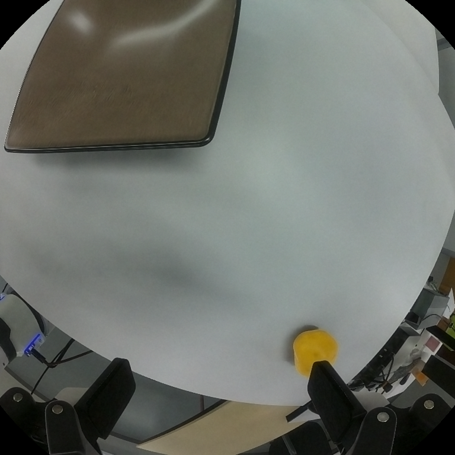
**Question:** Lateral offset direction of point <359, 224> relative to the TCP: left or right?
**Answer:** right

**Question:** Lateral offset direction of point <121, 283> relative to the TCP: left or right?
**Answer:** left

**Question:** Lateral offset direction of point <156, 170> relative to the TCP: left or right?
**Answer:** left

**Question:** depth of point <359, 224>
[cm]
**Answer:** 22.0 cm

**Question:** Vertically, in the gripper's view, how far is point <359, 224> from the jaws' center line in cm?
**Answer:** 7.5 cm up

